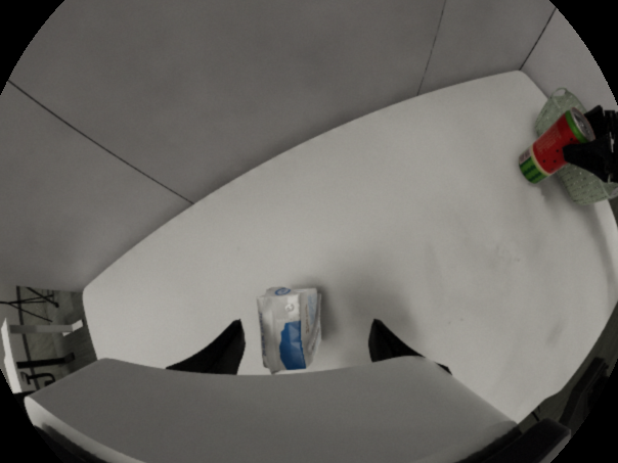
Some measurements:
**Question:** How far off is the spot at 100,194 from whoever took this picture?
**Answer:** About 0.19 meters.

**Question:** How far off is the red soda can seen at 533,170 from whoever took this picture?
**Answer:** About 0.22 meters.

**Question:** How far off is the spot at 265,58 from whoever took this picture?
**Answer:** About 0.17 meters.

